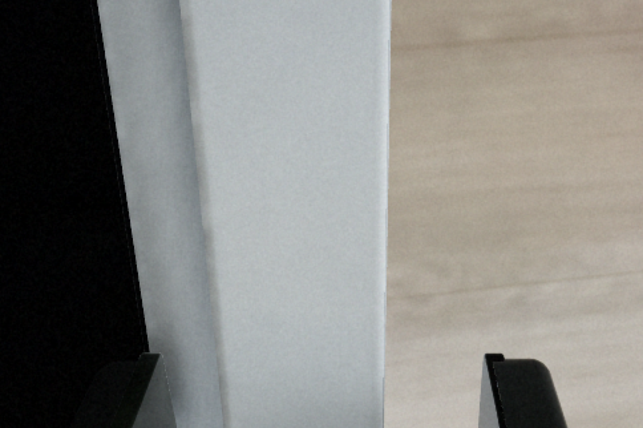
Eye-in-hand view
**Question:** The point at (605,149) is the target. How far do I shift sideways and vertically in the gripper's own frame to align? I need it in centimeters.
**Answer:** 16.0 centimeters right, 12.4 centimeters down.

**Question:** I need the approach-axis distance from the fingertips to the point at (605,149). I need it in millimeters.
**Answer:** Approximately 396 millimeters.

